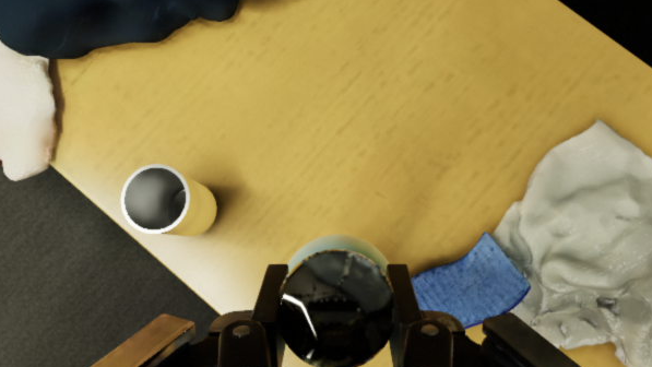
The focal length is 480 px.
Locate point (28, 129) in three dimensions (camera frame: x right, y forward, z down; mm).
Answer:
(-293, 494, -52)

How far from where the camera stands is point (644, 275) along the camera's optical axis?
0.383m

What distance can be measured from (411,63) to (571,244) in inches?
9.06

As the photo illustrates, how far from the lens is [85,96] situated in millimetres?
515

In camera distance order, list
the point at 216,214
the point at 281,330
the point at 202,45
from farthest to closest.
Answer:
1. the point at 202,45
2. the point at 216,214
3. the point at 281,330

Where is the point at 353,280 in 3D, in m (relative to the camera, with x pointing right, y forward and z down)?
(0.008, 0.144, 0.030)

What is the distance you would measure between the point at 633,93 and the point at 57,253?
1.307 m

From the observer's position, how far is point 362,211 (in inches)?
18.49

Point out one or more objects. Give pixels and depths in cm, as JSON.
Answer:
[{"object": "white crumpled cloth", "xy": [612, 279], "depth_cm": 37.5}, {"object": "metal cup", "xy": [162, 197], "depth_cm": 46.7}]

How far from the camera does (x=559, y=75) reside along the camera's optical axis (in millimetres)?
476

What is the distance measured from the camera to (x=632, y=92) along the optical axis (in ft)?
1.531

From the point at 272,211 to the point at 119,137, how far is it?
176mm

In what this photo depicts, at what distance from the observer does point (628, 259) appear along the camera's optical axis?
1.255ft

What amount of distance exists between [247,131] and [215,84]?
0.060 metres

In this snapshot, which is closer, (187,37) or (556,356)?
(556,356)

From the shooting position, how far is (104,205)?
49.3cm

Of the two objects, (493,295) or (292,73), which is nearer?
(493,295)

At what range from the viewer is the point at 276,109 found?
495 millimetres
